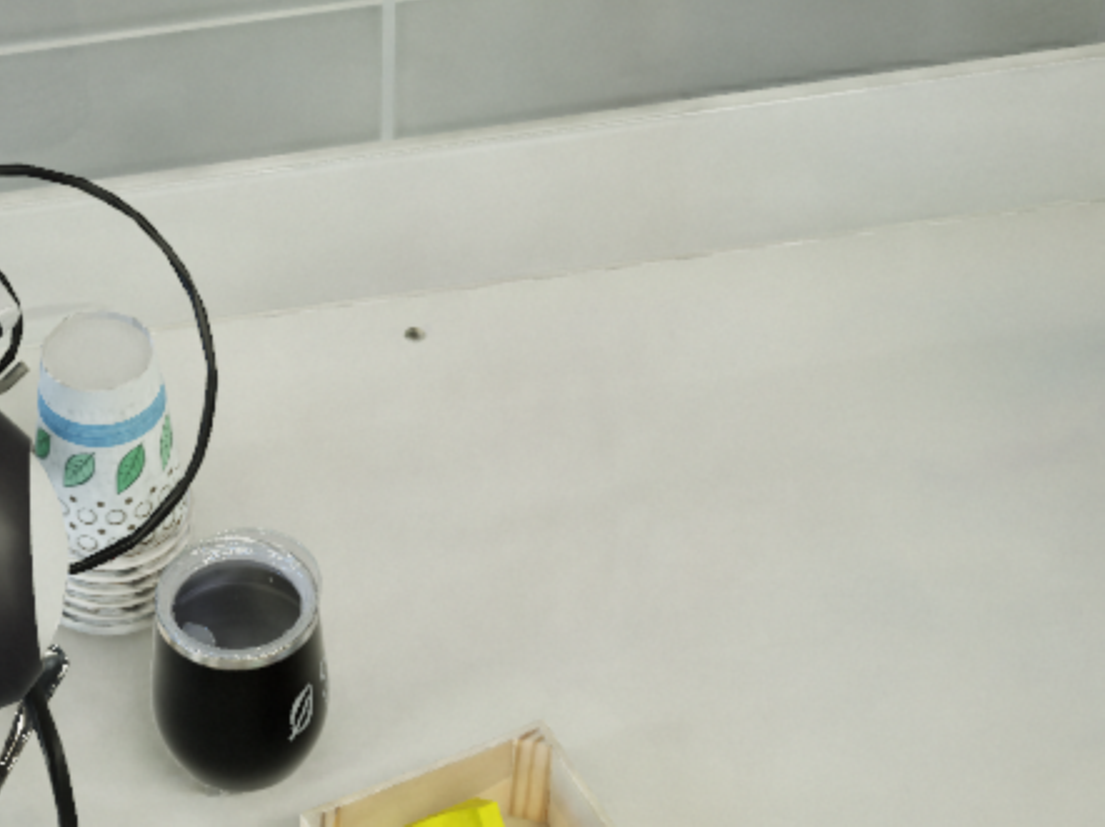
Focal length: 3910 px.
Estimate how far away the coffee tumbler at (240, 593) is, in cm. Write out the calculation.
True span ~ 8.1 cm
Opposite edges: (155, 593), (322, 593)
Apparent span = 322 - 155 = 167 px
Depth = focal length * true span / apparent span = 3910 * 8.1 / 167 = 189.6 cm
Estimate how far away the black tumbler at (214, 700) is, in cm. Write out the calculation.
True span ~ 8.8 cm
Opposite edges: (150, 703), (329, 695)
Apparent span = sqrt((329 - 150)**2 + (703 - 695)**2) = 179 px
Depth = focal length * true span / apparent span = 3910 * 8.8 / 179 = 192.2 cm
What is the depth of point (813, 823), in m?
1.93
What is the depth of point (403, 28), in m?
2.10
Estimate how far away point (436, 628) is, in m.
2.03
